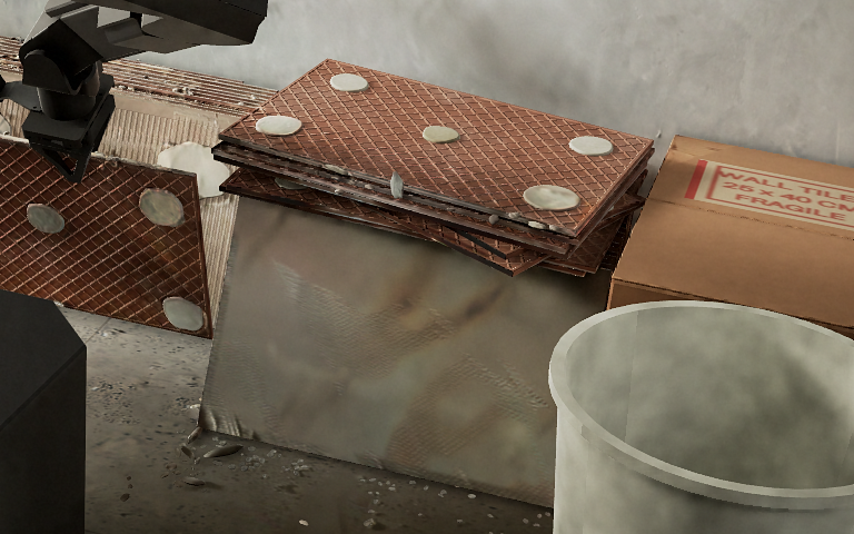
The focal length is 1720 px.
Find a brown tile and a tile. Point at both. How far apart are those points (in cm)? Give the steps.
Brown tile: at (496, 167), depth ≈ 176.7 cm
Tile: at (326, 214), depth ≈ 177.1 cm
Offset across the image ≈ 18.1 cm
Depth offset = 177.1 − 176.7 = 0.4 cm
Distance = √(offset across the image² + depth offset²) = √(18.1² + 0.4²) = 18.1 cm
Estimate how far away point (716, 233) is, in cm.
171.5
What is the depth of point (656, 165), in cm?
198.4
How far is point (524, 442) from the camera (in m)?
1.74
